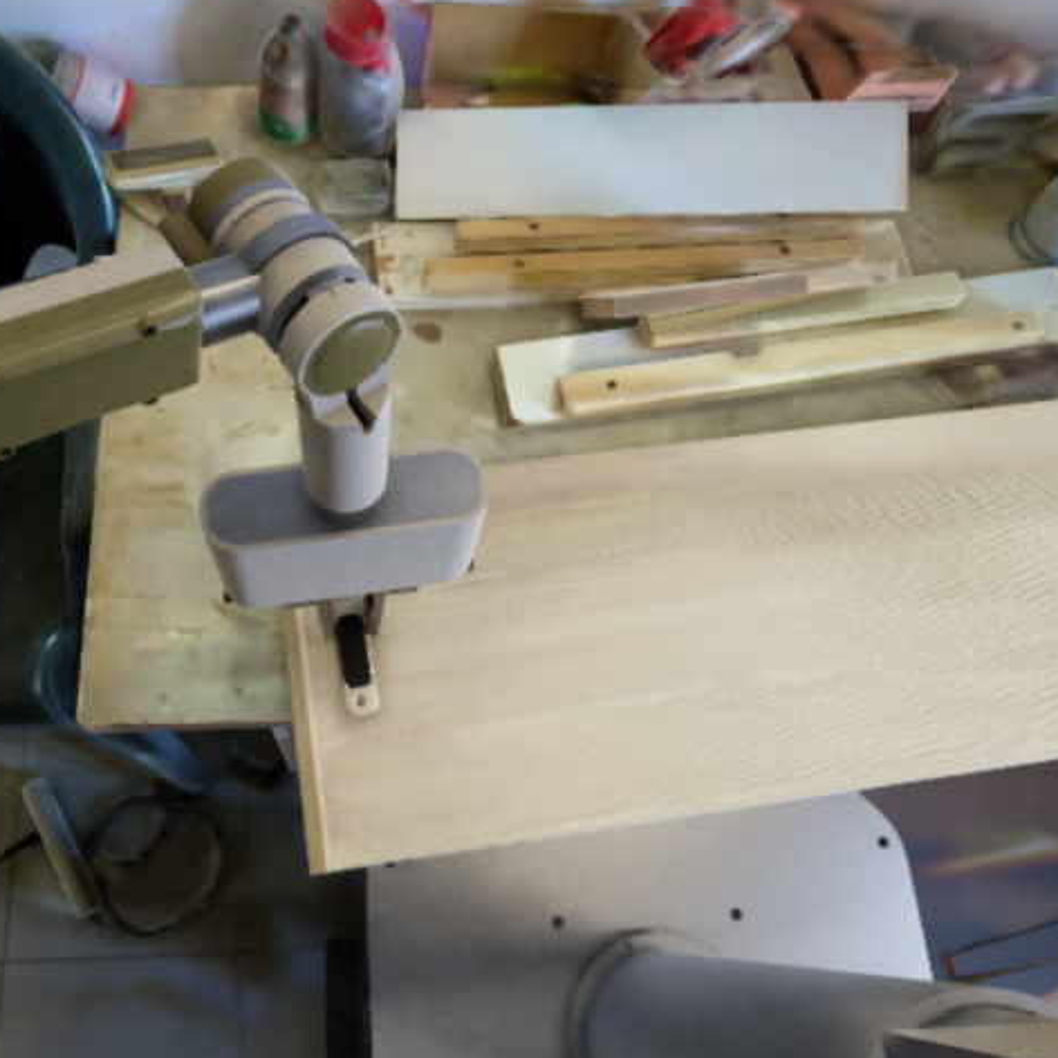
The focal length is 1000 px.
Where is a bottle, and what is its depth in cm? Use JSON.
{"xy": [299, 59], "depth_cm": 81.6}
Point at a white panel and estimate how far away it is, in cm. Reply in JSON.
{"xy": [691, 166], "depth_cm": 83.4}
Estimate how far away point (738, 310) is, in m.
0.805
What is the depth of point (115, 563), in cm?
73.3
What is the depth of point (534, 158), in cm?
84.0
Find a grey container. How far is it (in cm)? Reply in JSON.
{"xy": [366, 101], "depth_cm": 81.5}
